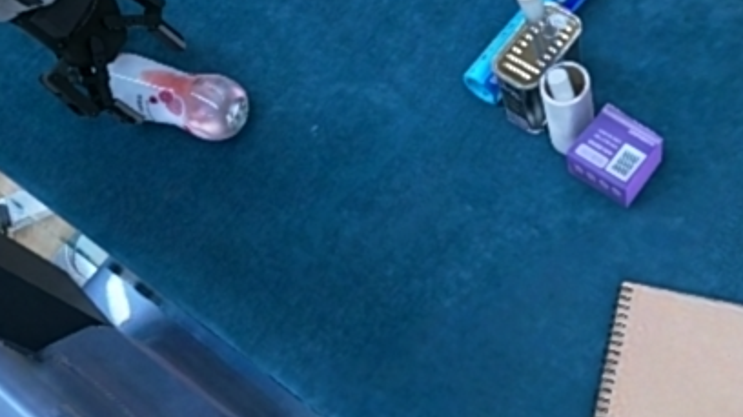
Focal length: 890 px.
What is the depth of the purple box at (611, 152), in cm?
86.7
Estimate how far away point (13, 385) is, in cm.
85.8
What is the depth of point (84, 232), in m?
0.944
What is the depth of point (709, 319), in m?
0.788
